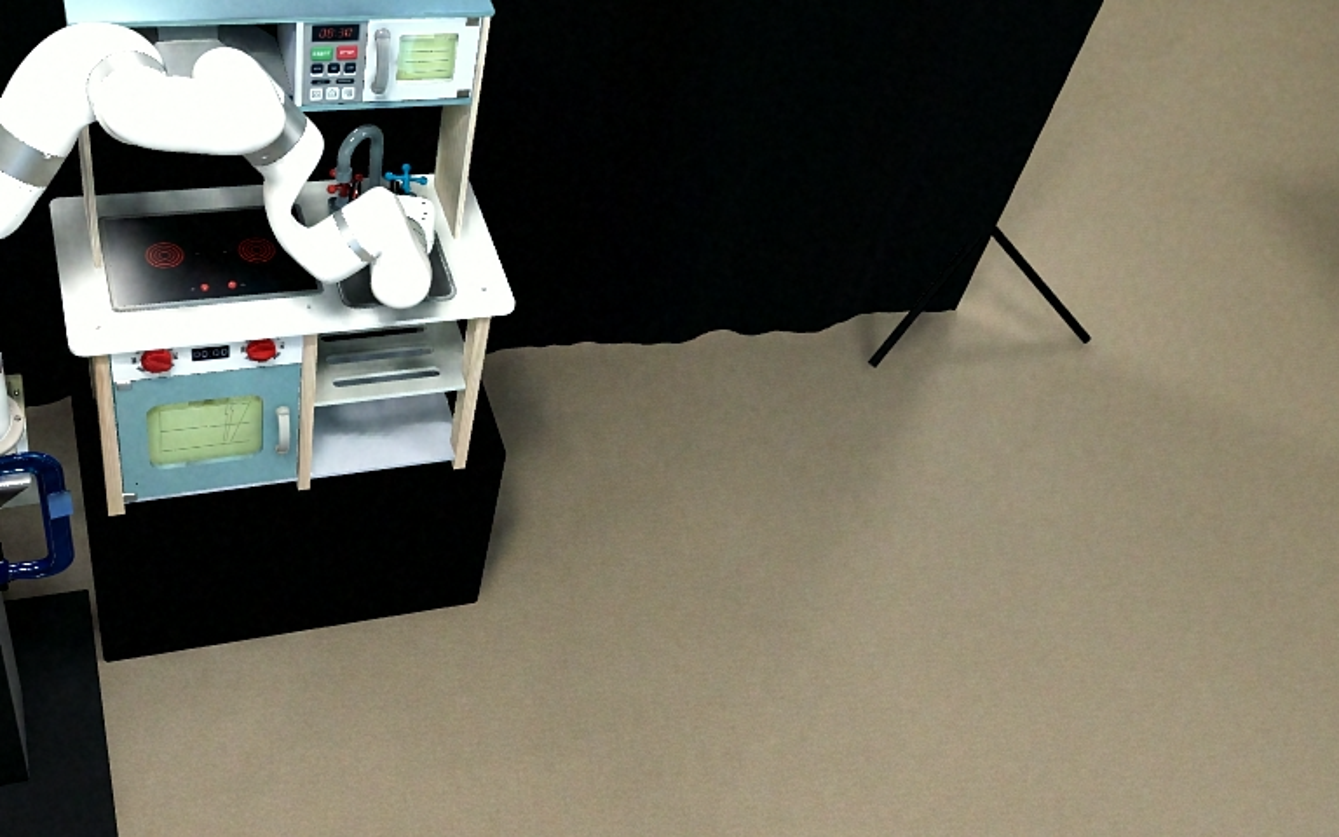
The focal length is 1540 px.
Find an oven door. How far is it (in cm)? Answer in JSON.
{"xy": [196, 442], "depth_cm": 220.2}
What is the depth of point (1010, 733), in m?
2.841
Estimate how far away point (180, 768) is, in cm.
247.1
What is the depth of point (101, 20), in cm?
178.7
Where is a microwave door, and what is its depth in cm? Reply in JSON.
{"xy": [421, 53], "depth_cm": 198.0}
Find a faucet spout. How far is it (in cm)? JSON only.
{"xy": [377, 150], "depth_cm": 214.6}
